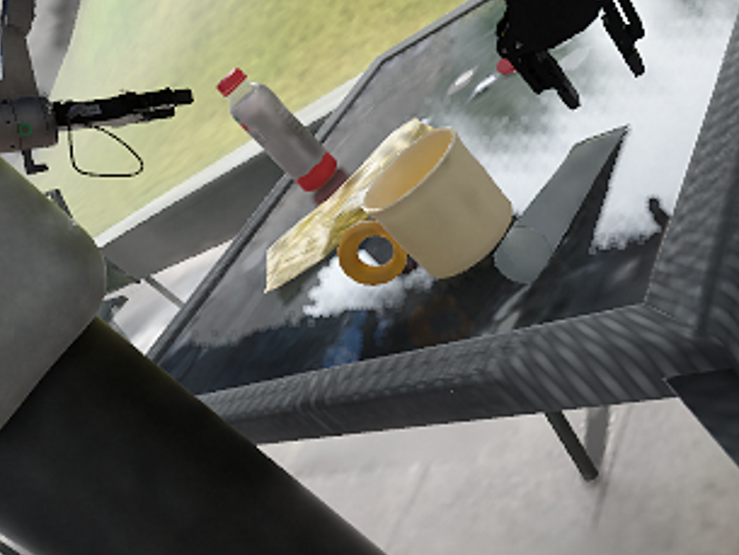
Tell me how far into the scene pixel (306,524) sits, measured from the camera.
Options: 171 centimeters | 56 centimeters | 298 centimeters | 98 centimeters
56 centimeters
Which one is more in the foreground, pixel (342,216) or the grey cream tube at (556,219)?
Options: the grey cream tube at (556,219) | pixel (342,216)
the grey cream tube at (556,219)
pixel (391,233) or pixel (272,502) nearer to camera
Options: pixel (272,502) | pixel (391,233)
pixel (272,502)
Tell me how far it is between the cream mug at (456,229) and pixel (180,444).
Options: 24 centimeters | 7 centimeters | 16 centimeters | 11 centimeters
24 centimeters
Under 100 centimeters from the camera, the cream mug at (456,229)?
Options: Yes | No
Yes
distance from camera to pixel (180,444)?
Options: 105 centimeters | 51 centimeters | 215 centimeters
51 centimeters
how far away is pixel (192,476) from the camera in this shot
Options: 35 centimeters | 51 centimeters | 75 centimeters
51 centimeters
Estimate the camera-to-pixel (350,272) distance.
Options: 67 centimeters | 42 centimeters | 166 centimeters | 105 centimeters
67 centimeters
